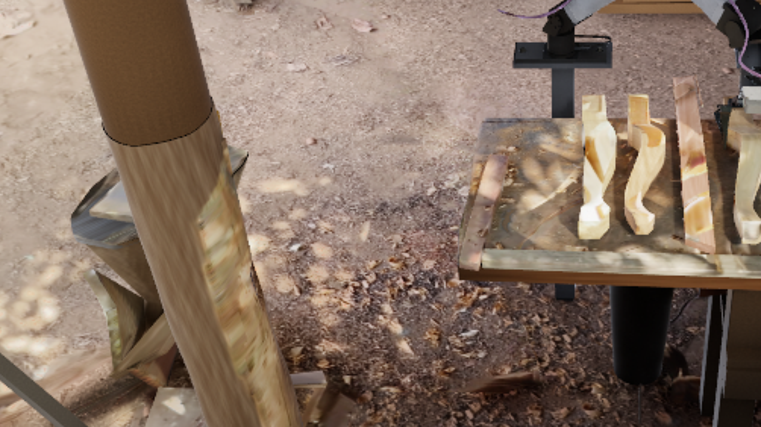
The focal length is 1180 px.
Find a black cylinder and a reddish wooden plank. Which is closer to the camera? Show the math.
Black cylinder: at (637, 362), depth ≈ 289.0 cm
Reddish wooden plank: at (699, 187), depth ≈ 228.7 cm
Depths: 228.7 < 289.0
Closer: reddish wooden plank
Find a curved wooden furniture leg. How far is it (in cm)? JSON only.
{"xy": [638, 121], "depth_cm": 241.5}
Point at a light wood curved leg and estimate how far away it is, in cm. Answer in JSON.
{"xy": [752, 153], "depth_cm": 228.6}
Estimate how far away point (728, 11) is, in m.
2.248
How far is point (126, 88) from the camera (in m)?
1.857
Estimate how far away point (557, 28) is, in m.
2.623
